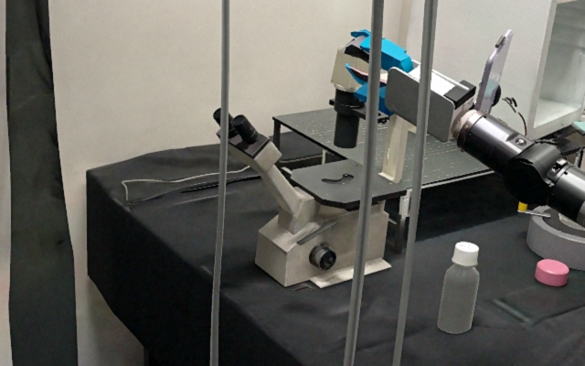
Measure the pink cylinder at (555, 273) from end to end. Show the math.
Actual span ≈ 6.1 cm
Edges: (536, 269), (567, 276)
Span in the image = √((567 - 536)² + (276 - 269)²) = 32 px
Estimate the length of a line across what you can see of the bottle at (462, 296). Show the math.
Actual span ≈ 5.9 cm
Edges: (442, 293), (476, 299)
Span in the image = √((476 - 442)² + (299 - 293)²) = 35 px
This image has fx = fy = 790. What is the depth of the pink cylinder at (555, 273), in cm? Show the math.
Depth = focal length × actual span / span in the image = 790 × 6.1 / 32 = 150.6 cm
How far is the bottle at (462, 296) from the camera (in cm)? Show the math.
Depth = focal length × actual span / span in the image = 790 × 5.9 / 35 = 133.2 cm
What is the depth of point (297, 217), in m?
1.474
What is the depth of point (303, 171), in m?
1.576
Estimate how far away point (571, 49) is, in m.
1.941
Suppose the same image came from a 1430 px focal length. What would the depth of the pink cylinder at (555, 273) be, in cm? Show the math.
Depth = focal length × actual span / span in the image = 1430 × 6.1 / 32 = 272.6 cm
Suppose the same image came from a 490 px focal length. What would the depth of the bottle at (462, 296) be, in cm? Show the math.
Depth = focal length × actual span / span in the image = 490 × 5.9 / 35 = 82.6 cm
